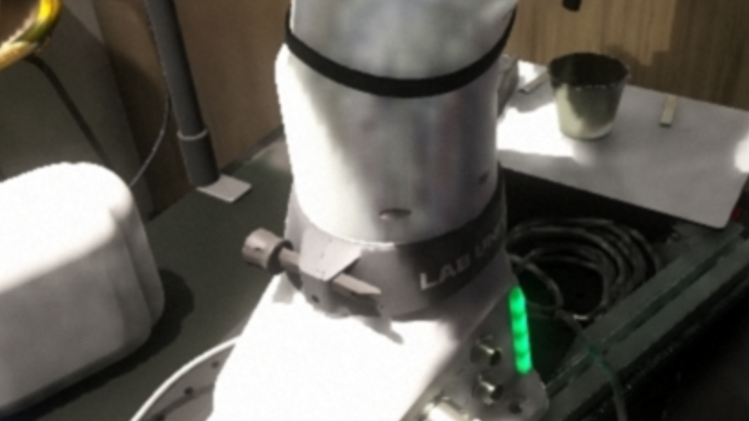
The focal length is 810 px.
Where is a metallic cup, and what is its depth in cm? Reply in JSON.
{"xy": [585, 117], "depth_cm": 70.1}
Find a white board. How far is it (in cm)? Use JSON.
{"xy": [671, 146], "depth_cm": 71.5}
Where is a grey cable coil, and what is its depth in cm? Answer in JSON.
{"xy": [538, 228], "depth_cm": 64.9}
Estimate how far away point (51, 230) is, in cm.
51.4
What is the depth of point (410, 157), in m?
0.373
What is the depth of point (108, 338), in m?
0.556
